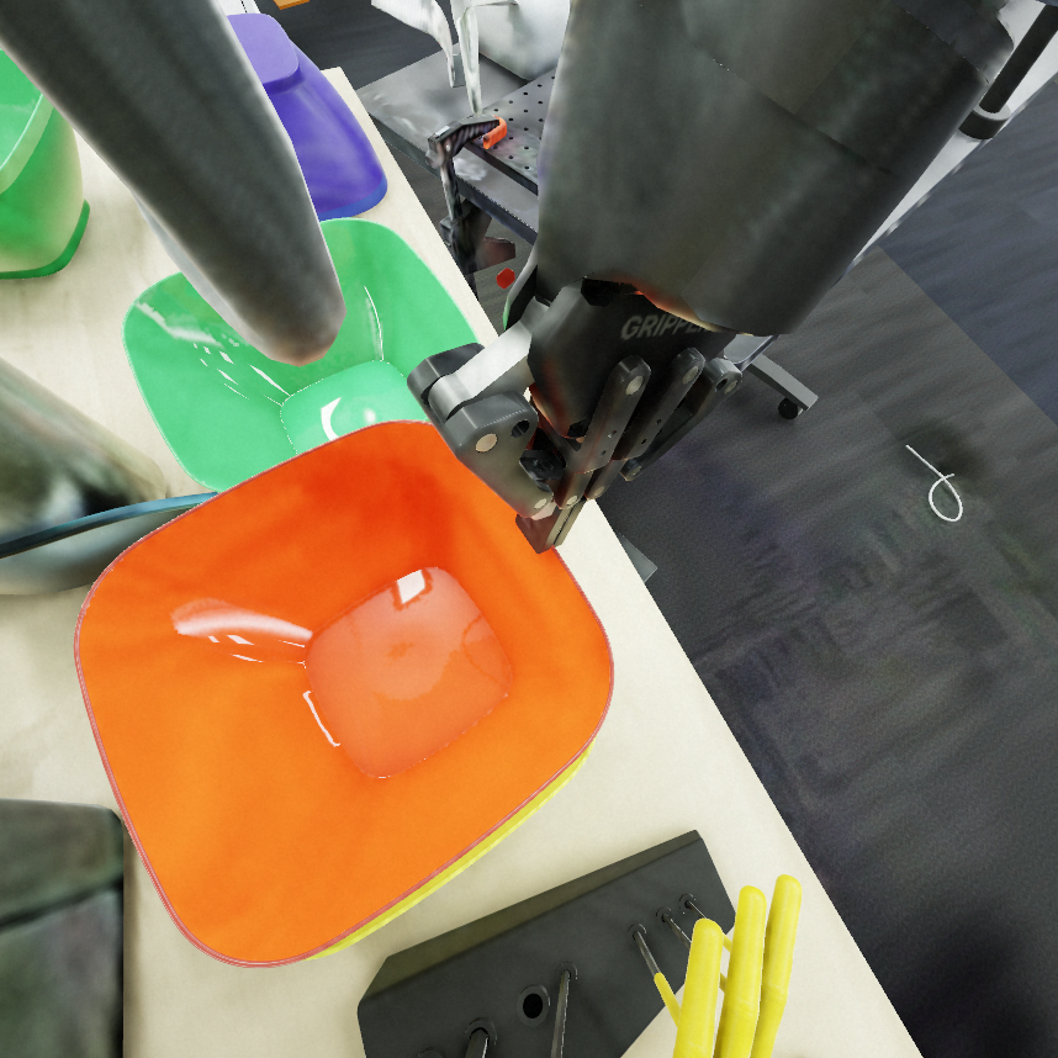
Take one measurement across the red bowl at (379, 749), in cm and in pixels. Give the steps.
True span ~ 20.2 cm
Opposite edges: (220, 493), (445, 869)
Span in the image = sqrt((445 - 220)**2 + (869 - 493)**2) = 438 px
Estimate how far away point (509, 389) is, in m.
0.112
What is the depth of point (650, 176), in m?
0.075
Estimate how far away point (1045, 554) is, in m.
1.362
